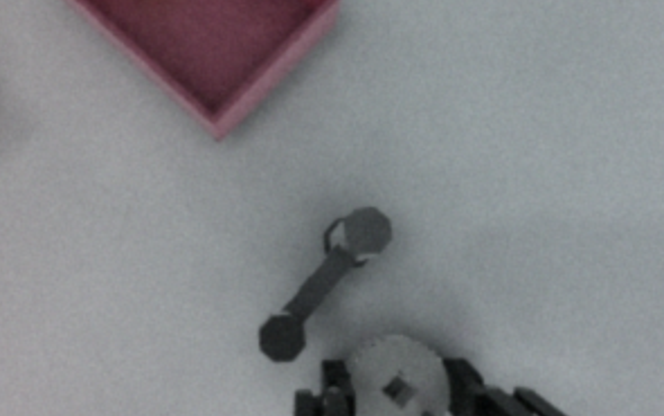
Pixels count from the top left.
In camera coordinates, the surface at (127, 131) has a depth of 21.2 cm.
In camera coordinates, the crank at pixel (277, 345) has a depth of 15.0 cm.
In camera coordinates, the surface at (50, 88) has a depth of 21.0 cm.
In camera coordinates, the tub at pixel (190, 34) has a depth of 21.7 cm.
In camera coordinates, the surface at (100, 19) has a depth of 19.2 cm.
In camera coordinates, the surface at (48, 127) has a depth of 20.8 cm.
